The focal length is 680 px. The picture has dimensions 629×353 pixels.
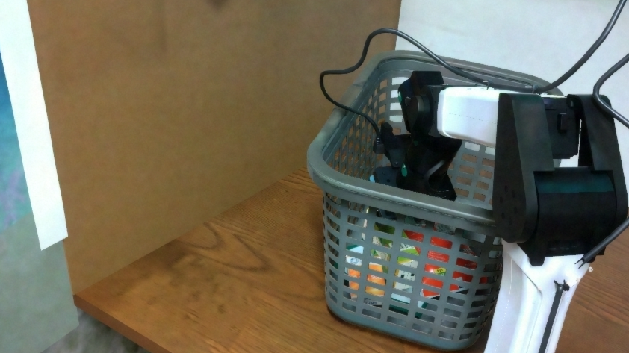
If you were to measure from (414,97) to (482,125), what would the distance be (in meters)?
0.142

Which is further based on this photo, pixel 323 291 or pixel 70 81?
pixel 323 291

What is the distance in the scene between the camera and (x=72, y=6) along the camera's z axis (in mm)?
811

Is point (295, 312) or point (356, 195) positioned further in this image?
point (295, 312)

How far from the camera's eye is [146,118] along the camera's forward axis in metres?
0.969

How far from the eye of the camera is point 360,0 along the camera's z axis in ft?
4.188

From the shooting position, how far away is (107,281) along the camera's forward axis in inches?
40.09

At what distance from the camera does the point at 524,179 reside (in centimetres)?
53.8

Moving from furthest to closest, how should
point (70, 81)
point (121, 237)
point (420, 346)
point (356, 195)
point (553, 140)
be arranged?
point (121, 237) > point (420, 346) > point (70, 81) > point (356, 195) > point (553, 140)

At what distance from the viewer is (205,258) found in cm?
108.1

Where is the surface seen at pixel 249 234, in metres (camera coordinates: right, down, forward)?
(-0.110, 0.098, 1.141)

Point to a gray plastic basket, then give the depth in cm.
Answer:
[466,308], 86.4 cm

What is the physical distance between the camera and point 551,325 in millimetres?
587

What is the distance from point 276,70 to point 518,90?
23.34 inches

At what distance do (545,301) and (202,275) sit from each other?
0.596 meters

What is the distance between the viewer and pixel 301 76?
48.01 inches

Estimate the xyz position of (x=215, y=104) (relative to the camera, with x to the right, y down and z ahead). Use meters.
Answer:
(-0.156, -0.113, 1.070)

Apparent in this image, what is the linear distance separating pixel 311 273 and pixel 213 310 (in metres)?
0.171
